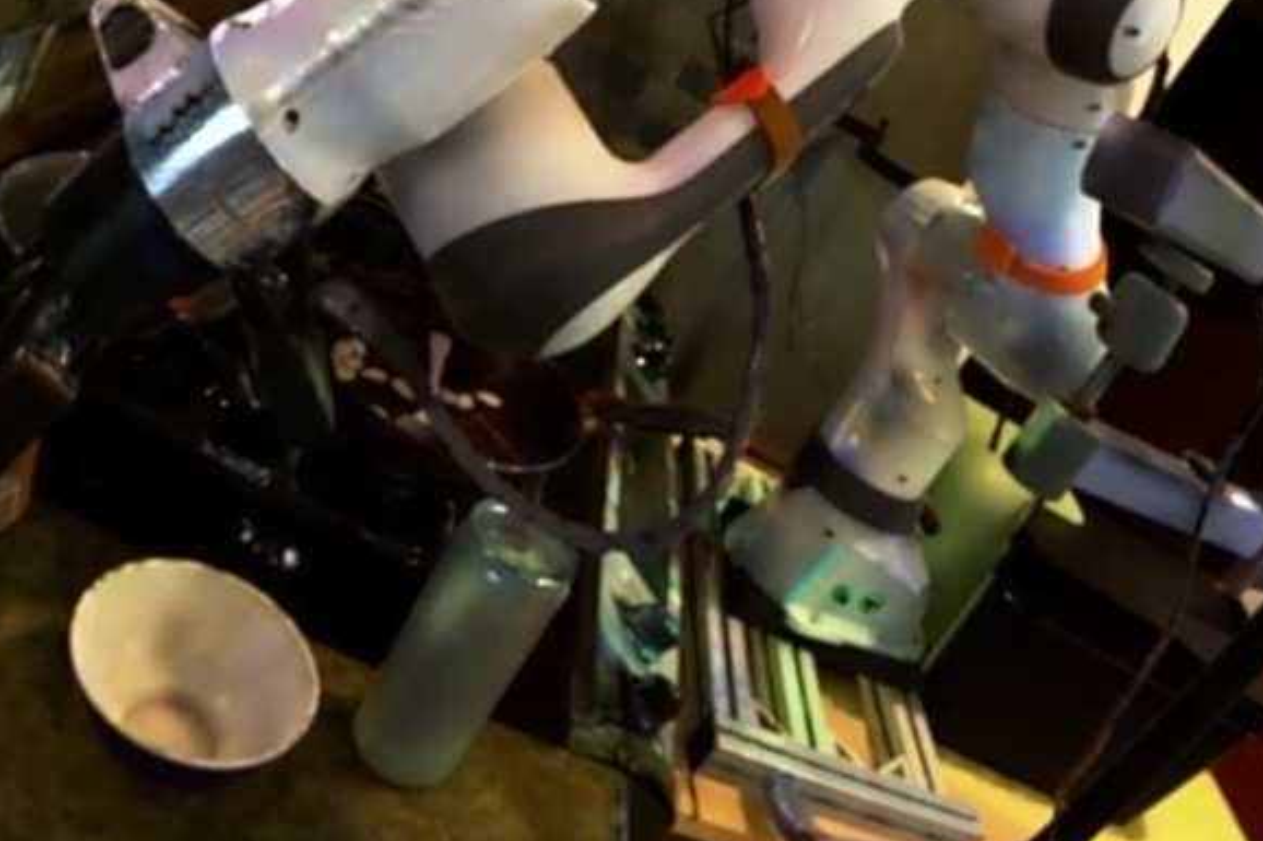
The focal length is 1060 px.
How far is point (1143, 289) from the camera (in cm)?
39.4
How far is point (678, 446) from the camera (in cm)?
121.6
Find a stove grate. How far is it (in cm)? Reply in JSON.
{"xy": [193, 418], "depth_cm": 55.9}
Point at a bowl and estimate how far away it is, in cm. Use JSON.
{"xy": [160, 643], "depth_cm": 43.1}
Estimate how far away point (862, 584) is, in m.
0.95
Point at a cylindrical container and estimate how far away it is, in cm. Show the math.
Location: (440, 669)
Opposite edges: (406, 620), (511, 678)
Size in the image = √((511 − 406)² + (678 − 620)²) = 120 px
Physical size ≈ 5.5 cm
Depth = focal length × physical size ÷ size in the image = 1060 × 5.5 ÷ 120 = 48.6 cm
